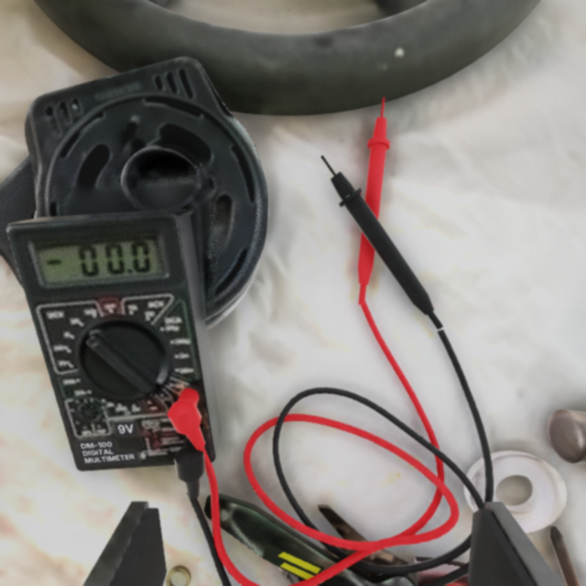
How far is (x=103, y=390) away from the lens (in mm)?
170

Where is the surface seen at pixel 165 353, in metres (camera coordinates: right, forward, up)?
(-0.056, 0.166, -0.027)

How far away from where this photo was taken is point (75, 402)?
0.563 ft

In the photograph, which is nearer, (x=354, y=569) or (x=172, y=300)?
(x=172, y=300)

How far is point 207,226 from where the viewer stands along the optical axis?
0.184 m

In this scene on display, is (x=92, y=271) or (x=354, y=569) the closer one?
(x=92, y=271)

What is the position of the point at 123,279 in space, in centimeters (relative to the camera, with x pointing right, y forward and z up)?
(-7.0, 15.5, 0.5)

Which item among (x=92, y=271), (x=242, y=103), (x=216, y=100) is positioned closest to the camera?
(x=92, y=271)

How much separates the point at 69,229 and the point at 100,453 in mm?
108

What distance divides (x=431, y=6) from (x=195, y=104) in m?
0.141

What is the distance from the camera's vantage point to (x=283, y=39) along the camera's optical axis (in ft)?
0.668

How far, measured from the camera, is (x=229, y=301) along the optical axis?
179 millimetres

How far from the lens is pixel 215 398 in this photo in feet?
0.638

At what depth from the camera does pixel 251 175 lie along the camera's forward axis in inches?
7.44

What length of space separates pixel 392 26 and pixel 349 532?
0.887 feet

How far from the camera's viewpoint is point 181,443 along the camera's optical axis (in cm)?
18.1

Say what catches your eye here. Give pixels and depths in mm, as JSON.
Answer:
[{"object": "black test probe", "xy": [372, 233], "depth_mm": 202}, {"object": "black multimeter", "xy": [112, 352], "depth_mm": 161}]

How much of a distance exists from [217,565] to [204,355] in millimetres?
103
